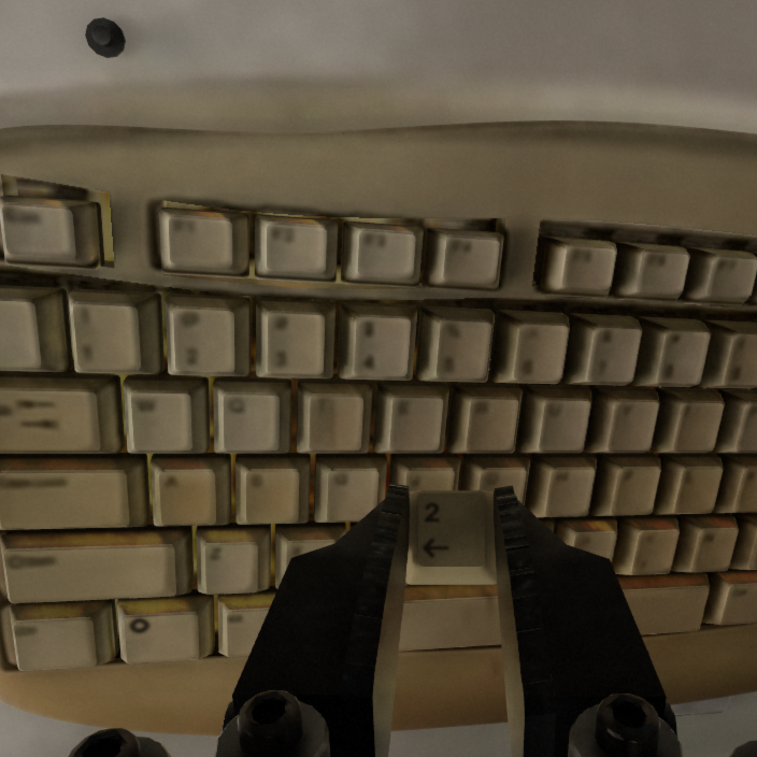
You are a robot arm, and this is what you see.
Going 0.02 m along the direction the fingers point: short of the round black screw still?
yes
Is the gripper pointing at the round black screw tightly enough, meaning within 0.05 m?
no
